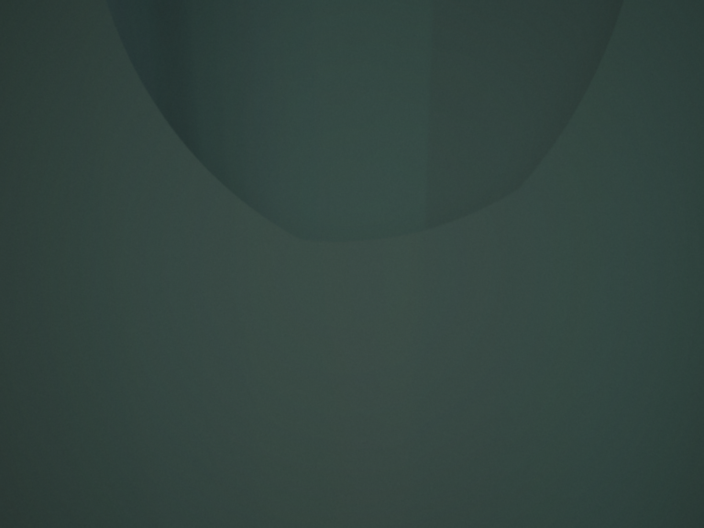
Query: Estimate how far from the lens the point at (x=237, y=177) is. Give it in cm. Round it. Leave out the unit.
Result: 8
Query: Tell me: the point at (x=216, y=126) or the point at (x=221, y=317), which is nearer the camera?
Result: point at (x=221, y=317)
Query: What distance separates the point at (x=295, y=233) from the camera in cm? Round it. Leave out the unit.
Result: 8
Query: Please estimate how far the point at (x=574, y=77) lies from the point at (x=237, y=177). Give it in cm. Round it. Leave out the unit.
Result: 3
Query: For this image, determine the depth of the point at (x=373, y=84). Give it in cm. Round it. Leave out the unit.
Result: 8
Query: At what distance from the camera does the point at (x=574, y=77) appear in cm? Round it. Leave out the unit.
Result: 7
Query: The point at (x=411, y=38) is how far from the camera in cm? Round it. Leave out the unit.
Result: 7
